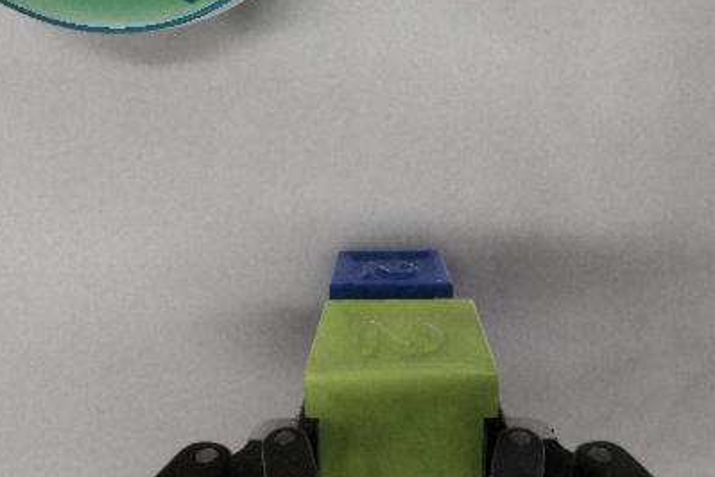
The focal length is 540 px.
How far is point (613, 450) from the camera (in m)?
0.13
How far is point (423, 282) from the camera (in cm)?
23.2
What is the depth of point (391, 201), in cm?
27.7
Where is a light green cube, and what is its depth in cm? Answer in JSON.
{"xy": [395, 364], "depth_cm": 15.4}
